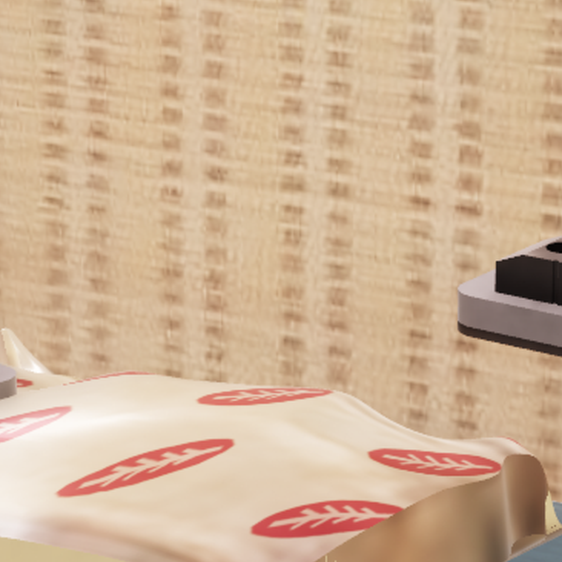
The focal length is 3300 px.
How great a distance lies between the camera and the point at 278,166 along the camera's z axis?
1436mm

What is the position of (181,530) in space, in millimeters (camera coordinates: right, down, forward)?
(-16, 39, 521)

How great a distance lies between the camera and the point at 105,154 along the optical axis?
148.2 cm

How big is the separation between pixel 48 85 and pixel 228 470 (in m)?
0.97

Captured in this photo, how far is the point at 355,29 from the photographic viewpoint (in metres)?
1.40

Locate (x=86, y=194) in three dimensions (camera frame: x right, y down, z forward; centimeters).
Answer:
(-8.8, -3.9, 149.2)

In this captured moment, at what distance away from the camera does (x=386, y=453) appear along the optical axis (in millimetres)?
541

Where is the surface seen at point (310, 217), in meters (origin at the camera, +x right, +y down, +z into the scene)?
(0.013, -0.028, 1.433)

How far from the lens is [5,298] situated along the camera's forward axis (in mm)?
1530

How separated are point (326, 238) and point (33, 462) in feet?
2.90

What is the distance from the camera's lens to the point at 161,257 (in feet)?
4.85

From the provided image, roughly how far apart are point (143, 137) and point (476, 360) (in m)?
0.19

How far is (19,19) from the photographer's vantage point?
1.49m

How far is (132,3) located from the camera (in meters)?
1.46

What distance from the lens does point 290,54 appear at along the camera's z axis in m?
1.42
